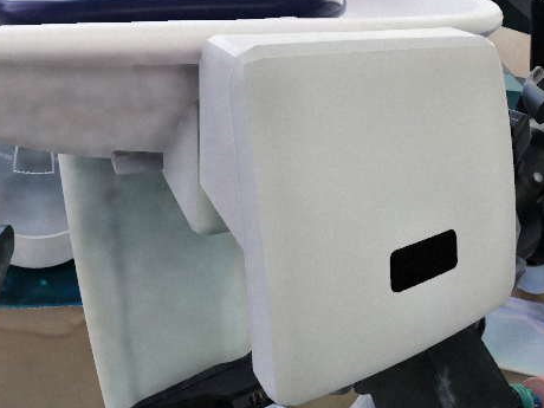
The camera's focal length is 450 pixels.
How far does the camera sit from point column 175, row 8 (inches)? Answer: Around 2 inches.
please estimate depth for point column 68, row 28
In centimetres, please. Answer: I'd estimate 3 centimetres.
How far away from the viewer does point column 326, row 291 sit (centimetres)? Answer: 3 centimetres.
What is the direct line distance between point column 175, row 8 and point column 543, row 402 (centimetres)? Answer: About 59 centimetres, straight-line.
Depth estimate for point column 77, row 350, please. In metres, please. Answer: Estimated at 0.41 metres.
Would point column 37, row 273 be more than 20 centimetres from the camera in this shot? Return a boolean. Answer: true
